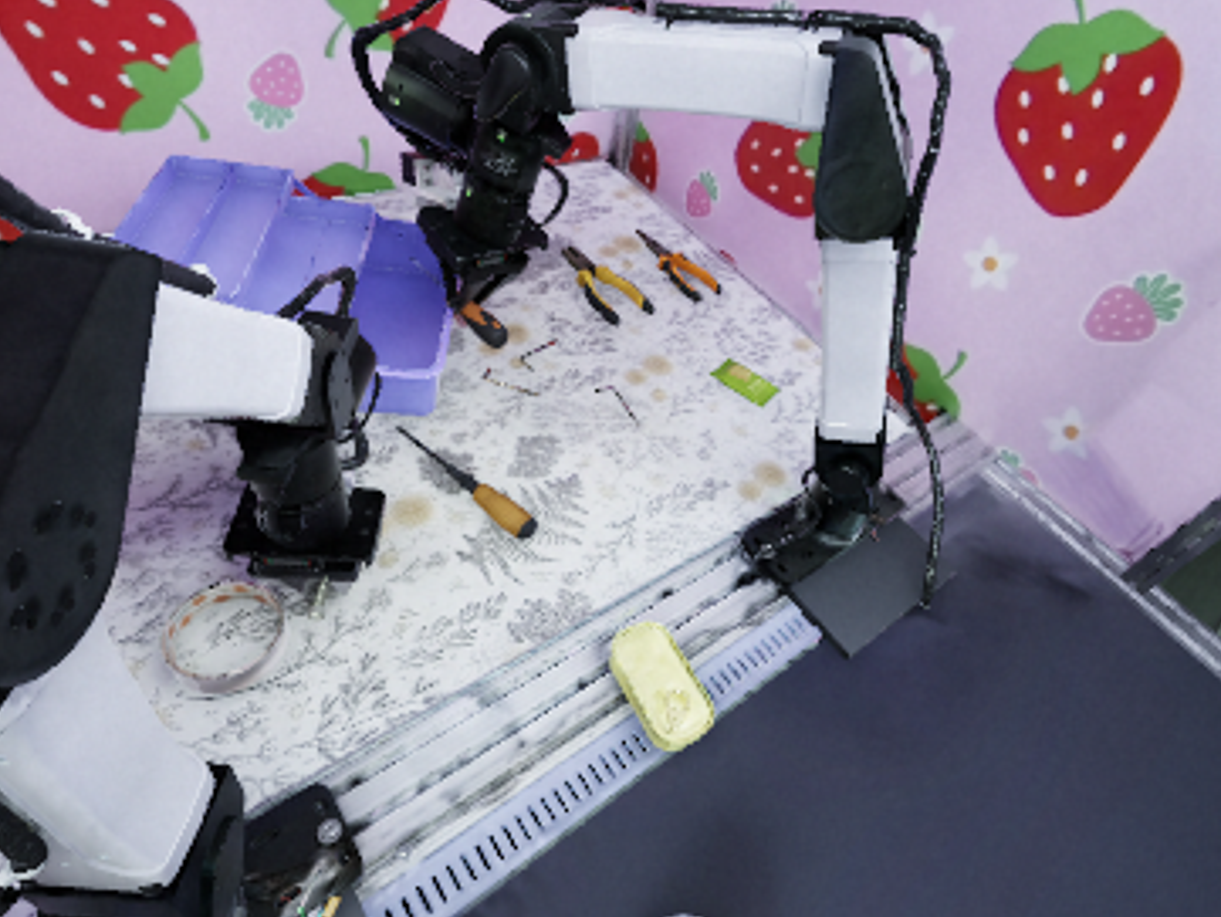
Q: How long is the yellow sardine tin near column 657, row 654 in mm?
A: 105
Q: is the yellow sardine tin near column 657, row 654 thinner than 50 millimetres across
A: No.
